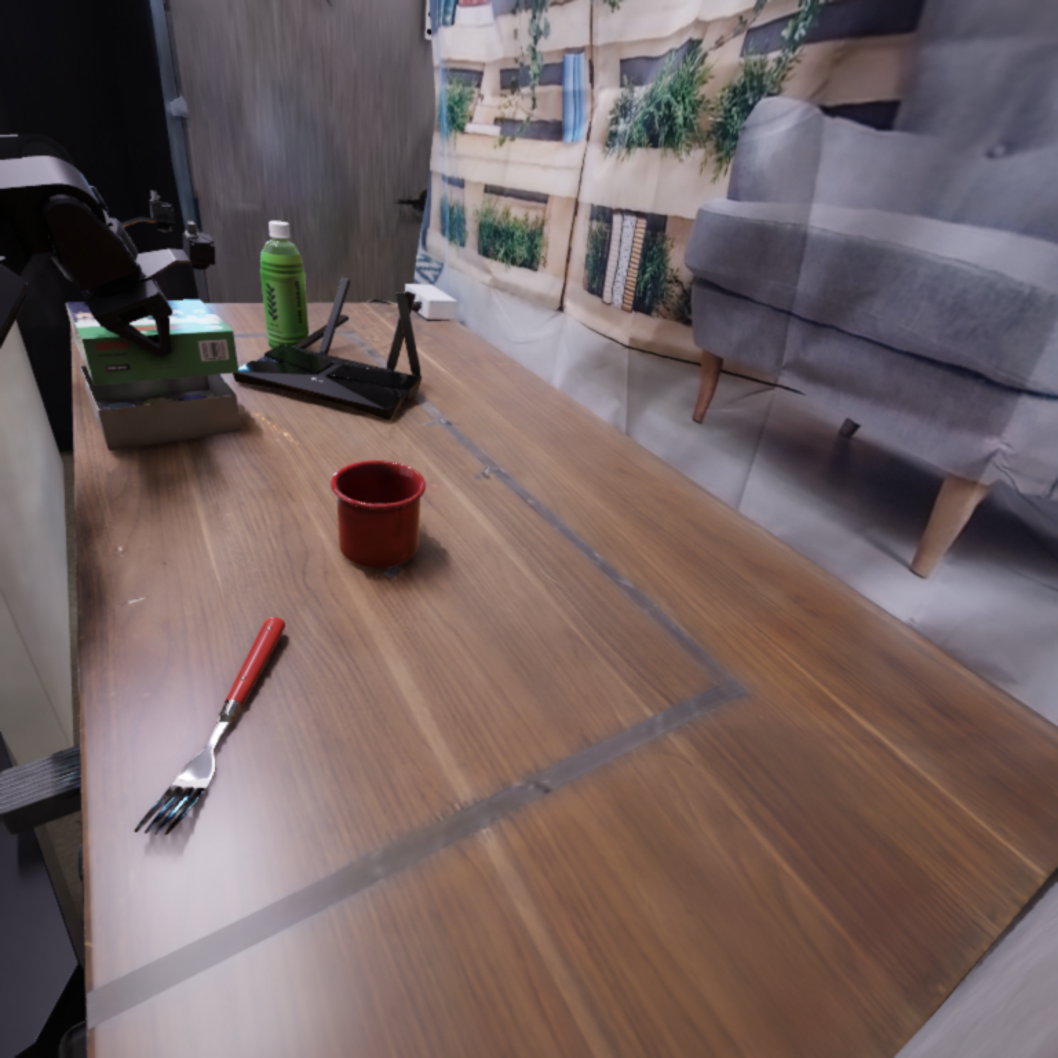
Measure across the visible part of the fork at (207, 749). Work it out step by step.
Physical size: about 18.1 cm
Edge pixels: (155, 834), (285, 626)
Apparent size = sqrt((285 - 155)^2 + (834 - 626)^2) = 245 px
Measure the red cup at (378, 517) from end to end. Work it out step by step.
Physical size: about 11.5 cm
Edge pixels: (378, 460), (378, 567)
Apparent size = 567 - 460 = 107 px
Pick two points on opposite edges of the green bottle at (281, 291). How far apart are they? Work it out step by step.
Physical size: about 6.9 cm
Edge pixels: (263, 293), (305, 290)
Apparent size = sqrt((305 - 263)^2 + (293 - 290)^2) = 42 px
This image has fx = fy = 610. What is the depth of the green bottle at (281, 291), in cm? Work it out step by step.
Distance = focal length * physical size / apparent size = 610 * 6.9 / 42 = 100.2 cm
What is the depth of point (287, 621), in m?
0.540
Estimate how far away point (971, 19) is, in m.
0.498
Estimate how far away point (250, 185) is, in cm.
219.0
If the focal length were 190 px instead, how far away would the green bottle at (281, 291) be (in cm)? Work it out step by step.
Distance = focal length * physical size / apparent size = 190 * 6.9 / 42 = 31.2 cm
